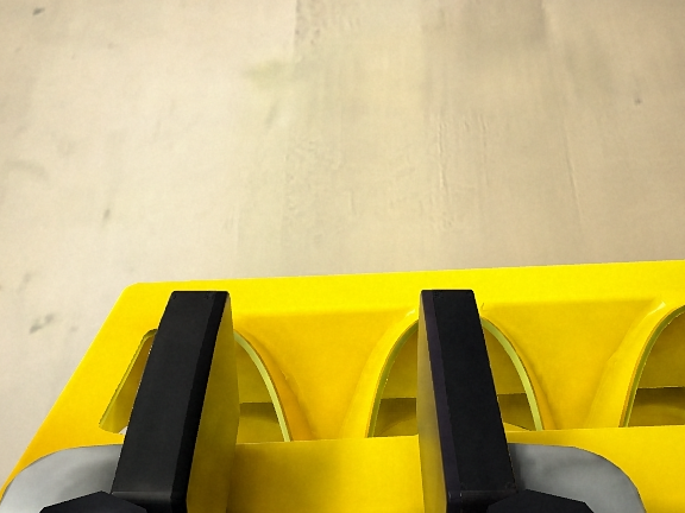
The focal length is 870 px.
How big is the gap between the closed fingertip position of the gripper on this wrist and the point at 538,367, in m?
0.063

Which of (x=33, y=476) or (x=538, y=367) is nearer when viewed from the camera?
(x=33, y=476)

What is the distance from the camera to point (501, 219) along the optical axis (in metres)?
0.271

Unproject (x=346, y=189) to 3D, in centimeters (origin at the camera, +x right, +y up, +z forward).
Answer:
(0.1, 2.2, 28.0)

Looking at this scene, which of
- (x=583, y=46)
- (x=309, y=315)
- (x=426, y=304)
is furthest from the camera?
(x=583, y=46)

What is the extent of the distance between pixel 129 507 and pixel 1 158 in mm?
244

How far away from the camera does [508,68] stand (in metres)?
0.307

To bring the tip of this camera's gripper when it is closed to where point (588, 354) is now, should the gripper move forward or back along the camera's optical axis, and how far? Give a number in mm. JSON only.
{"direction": "forward", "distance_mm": 47}

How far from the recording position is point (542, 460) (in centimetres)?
8.8

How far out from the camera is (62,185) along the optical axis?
0.285 meters

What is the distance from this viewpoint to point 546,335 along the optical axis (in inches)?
6.46

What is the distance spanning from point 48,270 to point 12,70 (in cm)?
9.2

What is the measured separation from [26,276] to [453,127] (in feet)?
0.476

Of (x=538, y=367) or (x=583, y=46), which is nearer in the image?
(x=538, y=367)

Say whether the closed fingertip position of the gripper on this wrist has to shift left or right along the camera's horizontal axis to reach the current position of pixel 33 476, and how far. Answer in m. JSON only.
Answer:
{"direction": "left", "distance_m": 0.029}

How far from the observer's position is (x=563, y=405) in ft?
0.548

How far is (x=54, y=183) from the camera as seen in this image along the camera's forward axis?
0.286 metres

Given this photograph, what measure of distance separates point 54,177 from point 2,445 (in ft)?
0.306

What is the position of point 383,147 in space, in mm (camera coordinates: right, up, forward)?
(14, 36, 289)

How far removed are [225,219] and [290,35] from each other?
8.6cm

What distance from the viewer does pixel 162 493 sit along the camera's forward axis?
8.0 cm

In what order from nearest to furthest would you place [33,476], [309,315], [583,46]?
[33,476] < [309,315] < [583,46]

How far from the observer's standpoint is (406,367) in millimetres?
196

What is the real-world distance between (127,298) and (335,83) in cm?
15.6

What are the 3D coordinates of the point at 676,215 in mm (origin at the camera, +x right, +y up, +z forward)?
(103, 13, 269)

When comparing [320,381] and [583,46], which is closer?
[320,381]

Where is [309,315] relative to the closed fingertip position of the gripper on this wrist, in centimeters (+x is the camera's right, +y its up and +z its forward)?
(-0.4, 0.2, 4.7)
